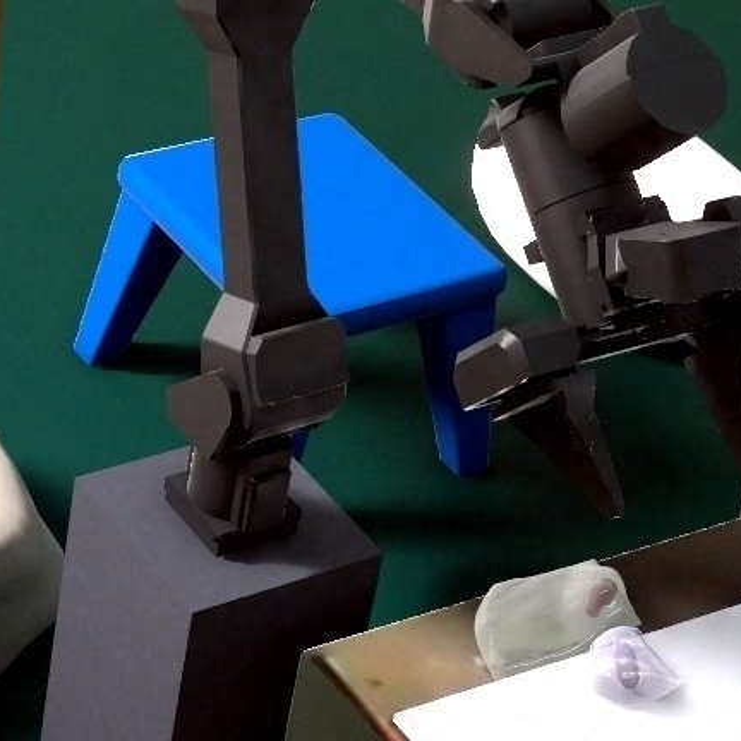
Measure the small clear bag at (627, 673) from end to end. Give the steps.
Physical span: about 5.3 cm
Opposite edges: (596, 638), (652, 701)
Span in pixels = sqrt((652 - 596)^2 + (701 - 638)^2) = 84 px
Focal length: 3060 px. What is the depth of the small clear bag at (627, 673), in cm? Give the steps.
Distance from the camera = focal length * physical span / span in pixels = 3060 * 5.3 / 84 = 193.1 cm
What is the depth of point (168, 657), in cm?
185.3
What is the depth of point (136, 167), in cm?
247.1
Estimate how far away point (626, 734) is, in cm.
178.9
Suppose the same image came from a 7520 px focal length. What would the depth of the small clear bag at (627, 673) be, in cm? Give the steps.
Distance from the camera = focal length * physical span / span in pixels = 7520 * 5.3 / 84 = 474.5 cm
